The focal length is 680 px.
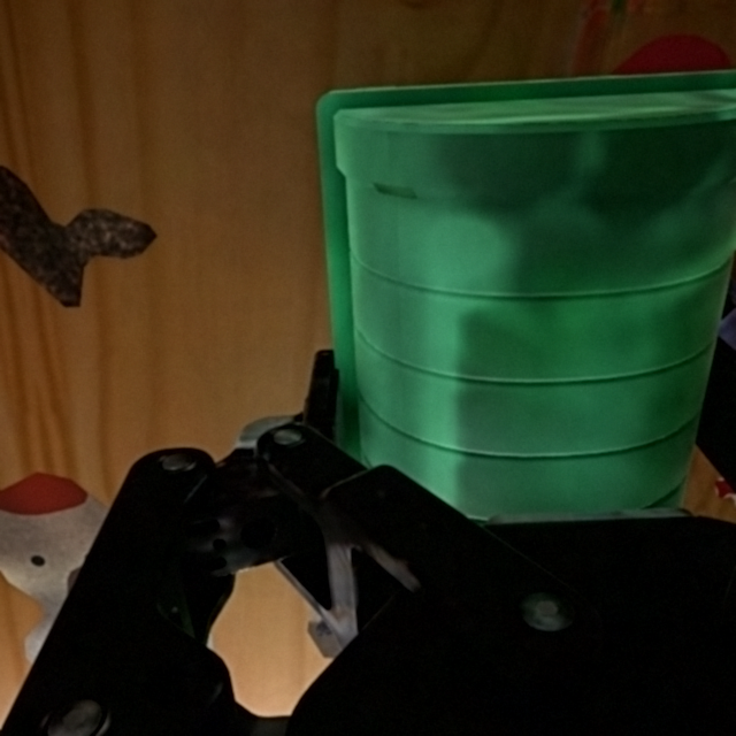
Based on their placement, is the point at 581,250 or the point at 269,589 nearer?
the point at 581,250

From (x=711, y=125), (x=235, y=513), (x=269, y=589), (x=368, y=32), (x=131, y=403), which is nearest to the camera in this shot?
(x=711, y=125)

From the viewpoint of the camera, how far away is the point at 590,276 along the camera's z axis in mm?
102

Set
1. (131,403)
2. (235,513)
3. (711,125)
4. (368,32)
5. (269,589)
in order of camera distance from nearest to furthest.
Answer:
(711,125) → (235,513) → (368,32) → (131,403) → (269,589)

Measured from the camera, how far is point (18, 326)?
25.9cm

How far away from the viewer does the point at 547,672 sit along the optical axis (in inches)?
2.75

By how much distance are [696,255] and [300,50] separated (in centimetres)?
16.0

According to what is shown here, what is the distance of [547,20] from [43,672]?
222mm

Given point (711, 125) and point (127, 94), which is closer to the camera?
point (711, 125)

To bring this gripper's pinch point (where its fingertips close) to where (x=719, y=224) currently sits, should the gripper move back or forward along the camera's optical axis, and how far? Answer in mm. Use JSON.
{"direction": "back", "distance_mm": 67}

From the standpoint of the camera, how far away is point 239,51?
219 millimetres

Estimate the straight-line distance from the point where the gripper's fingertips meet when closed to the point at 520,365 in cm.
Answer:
6.4

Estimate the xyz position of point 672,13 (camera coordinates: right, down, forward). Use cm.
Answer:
(9.6, -11.2, 21.7)

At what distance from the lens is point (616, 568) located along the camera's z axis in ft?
0.29

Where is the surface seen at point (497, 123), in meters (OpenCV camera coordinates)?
(0.018, -0.033, 0.093)

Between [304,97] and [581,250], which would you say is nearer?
[581,250]

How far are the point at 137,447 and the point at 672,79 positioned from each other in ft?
0.78

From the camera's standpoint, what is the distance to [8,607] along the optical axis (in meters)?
0.32

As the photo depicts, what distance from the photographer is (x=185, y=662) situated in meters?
0.08

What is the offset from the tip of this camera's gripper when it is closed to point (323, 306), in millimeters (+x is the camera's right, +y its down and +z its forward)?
(-50, -21, 86)

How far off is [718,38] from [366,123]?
0.18 m

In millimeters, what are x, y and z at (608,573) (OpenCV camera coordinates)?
(31, 26, 88)

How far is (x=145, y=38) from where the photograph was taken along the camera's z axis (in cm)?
21.7

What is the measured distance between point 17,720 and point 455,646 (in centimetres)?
4.7

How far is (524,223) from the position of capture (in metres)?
0.10

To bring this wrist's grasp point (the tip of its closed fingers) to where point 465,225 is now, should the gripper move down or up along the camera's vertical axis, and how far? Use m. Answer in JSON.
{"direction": "up", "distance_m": 0.019}
